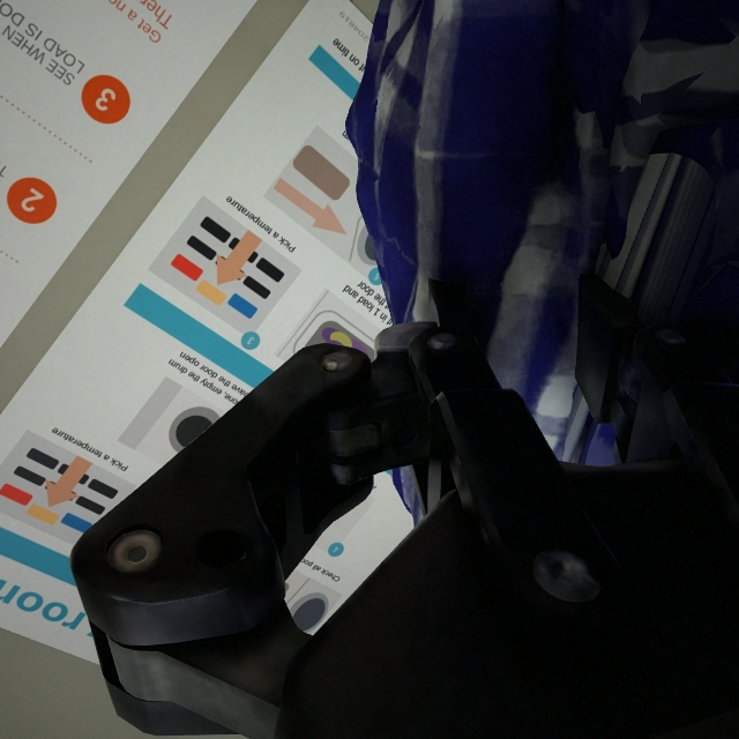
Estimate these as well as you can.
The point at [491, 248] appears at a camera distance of 14.7cm.
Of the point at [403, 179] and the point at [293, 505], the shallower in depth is the point at [293, 505].
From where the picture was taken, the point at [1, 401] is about 59.3cm away.
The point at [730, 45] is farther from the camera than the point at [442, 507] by 4.1cm.
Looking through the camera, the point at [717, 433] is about 9.3cm away.
